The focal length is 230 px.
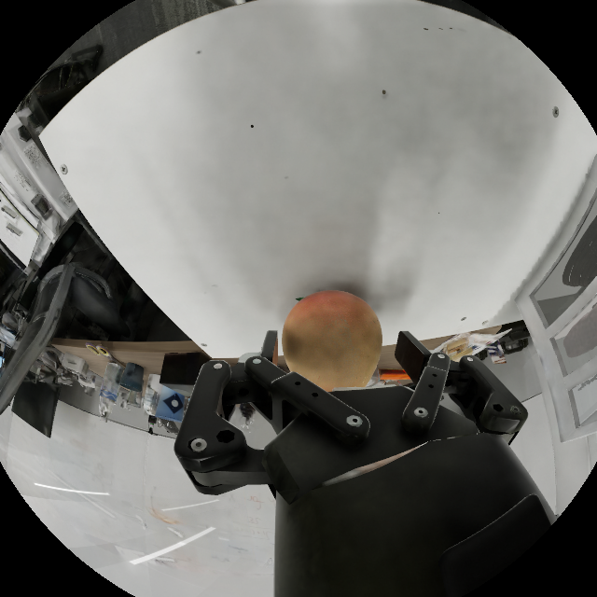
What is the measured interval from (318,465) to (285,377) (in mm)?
40

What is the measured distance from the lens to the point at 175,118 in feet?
0.24

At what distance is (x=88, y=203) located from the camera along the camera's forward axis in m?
0.10

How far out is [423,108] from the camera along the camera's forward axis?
7.1 cm

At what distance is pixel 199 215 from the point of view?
0.12 meters

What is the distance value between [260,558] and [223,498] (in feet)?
1.09

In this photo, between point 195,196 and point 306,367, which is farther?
point 306,367

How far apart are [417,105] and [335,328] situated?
128mm

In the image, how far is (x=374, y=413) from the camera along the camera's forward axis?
7.8 cm

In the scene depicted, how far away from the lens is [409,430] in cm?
6.6

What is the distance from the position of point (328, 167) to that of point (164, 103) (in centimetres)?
8.5

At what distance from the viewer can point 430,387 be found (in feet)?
0.27

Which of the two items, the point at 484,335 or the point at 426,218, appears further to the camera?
the point at 484,335

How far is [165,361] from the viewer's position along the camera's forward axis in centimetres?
46.1

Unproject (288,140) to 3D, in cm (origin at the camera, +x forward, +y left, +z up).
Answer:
(8.9, 0.4, 7.1)

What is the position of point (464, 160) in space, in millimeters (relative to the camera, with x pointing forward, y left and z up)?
(88, -88, 73)

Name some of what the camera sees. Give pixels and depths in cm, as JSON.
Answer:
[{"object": "water bottle", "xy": [115, 377], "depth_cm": 55.6}, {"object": "crumpled white sheet", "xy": [497, 354], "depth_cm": 46.2}]

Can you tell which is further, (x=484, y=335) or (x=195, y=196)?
(x=484, y=335)
